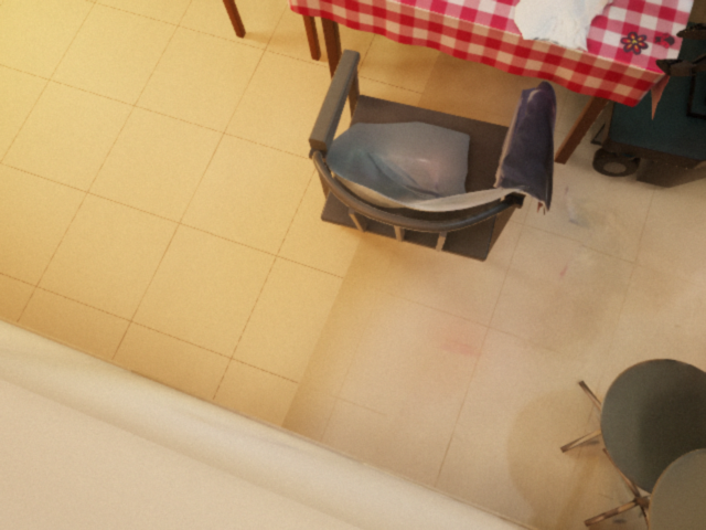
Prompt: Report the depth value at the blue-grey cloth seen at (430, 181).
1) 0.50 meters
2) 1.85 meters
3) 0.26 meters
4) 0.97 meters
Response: 2)

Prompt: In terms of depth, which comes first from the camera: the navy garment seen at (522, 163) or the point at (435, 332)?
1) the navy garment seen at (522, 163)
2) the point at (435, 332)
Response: 1)

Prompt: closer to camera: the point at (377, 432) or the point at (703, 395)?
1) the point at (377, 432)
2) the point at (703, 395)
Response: 2)

